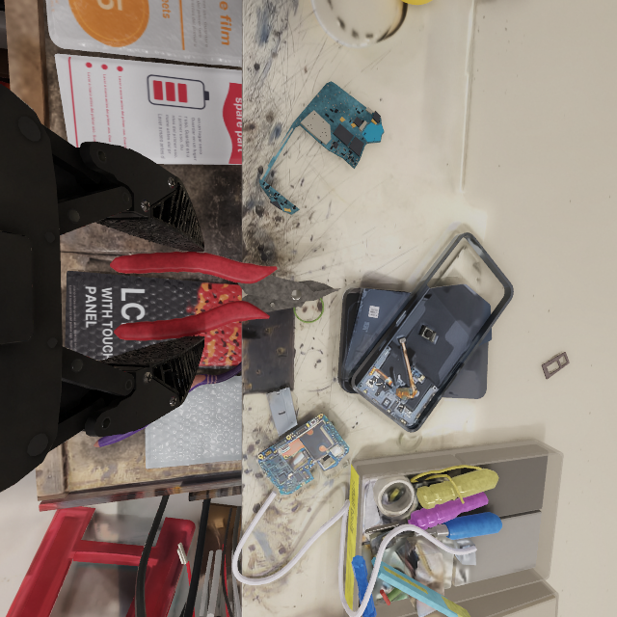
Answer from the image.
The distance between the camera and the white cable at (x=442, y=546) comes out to 27.7 centimetres.
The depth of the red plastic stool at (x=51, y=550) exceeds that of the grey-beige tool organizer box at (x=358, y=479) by 61.8 centimetres.
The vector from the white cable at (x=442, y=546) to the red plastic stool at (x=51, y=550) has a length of 116.4 centimetres.
